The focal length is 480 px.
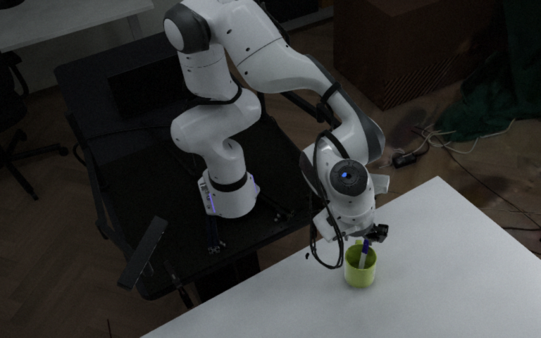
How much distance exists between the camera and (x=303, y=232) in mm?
2380

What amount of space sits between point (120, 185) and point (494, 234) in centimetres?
121.3

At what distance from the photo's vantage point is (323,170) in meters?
0.911

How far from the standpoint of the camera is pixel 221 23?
91.8 cm

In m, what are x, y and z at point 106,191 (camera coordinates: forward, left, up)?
(1.642, 0.566, -0.076)

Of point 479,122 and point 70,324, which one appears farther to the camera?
point 479,122

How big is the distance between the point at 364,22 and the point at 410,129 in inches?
26.87

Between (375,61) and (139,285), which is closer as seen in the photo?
(139,285)

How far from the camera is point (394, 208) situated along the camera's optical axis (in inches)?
59.97

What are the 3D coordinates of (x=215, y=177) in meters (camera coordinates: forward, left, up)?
(1.367, 0.156, -0.023)

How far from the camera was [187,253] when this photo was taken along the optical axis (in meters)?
1.424

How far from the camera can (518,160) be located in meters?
2.582

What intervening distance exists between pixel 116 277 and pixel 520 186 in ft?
6.828

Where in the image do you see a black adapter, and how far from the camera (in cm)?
(401, 164), 259.1 cm

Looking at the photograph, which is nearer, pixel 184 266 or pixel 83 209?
pixel 184 266

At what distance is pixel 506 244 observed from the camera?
1.390m

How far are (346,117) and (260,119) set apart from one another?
2.884ft

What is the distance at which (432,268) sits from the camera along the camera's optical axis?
135.7 cm
